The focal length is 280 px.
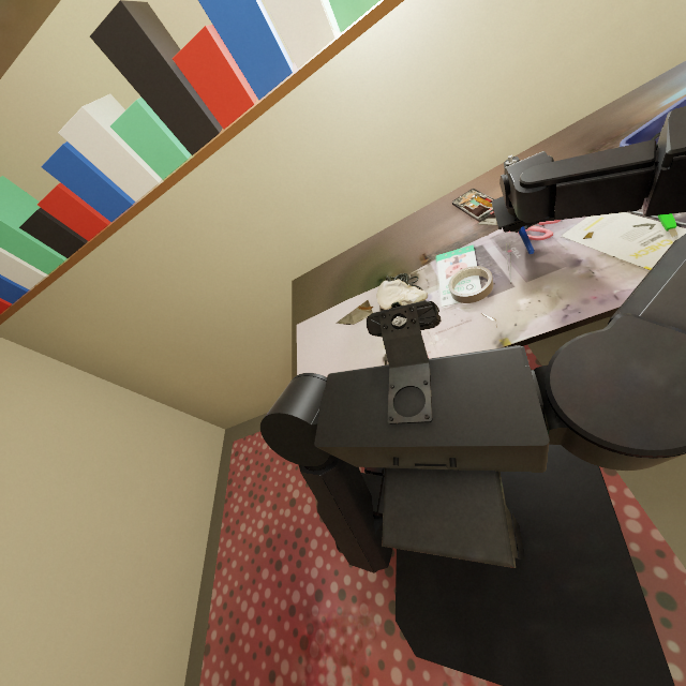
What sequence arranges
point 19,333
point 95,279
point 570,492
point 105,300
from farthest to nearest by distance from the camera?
1. point 19,333
2. point 105,300
3. point 95,279
4. point 570,492

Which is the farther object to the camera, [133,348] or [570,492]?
[133,348]

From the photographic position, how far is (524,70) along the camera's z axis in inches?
29.17

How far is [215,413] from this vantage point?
186.8cm

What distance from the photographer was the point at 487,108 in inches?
31.27

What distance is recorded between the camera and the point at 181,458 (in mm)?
1683

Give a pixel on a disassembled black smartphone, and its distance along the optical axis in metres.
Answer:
[477,204], 0.831 metres

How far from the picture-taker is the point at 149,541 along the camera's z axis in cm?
137.5

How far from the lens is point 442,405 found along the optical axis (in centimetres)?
32.3

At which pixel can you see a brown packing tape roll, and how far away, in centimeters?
[478,297], 64.9 centimeters

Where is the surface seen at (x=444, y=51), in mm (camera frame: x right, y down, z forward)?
(248, -712, 697)

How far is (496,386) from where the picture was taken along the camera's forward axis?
1.004 ft

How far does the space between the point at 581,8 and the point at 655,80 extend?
1.006ft

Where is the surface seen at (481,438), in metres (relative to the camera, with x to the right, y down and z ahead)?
(0.139, 0.096, 0.286)

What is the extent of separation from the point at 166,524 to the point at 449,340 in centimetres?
170.3

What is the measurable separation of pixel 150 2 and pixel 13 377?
1417mm

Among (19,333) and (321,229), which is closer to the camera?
(321,229)

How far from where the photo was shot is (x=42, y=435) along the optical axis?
1189 mm

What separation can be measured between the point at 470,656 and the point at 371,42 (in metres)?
1.551
